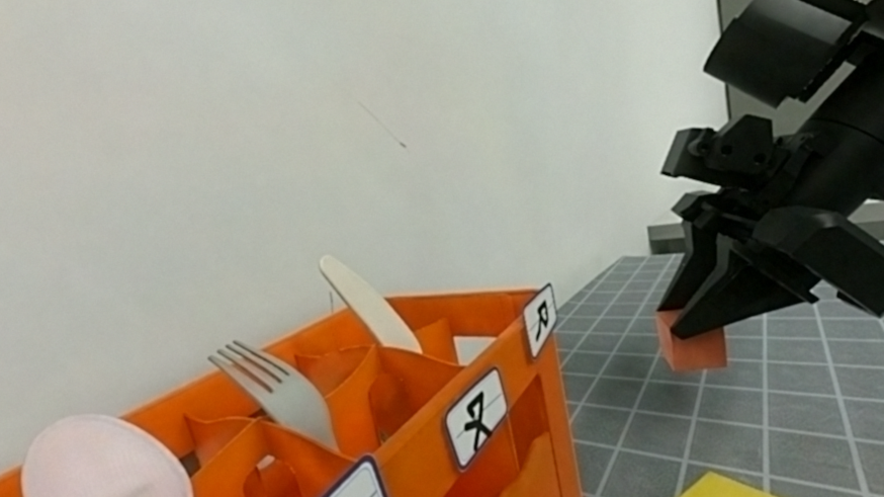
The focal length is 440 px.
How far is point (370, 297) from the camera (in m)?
0.20
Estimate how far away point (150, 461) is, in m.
0.12
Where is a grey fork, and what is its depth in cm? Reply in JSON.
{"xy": [296, 403], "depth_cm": 15.7}
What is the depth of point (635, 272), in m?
0.66
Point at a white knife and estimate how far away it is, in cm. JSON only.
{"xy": [345, 286], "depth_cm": 19.5}
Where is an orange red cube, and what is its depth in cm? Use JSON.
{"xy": [704, 355], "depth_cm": 30.7}
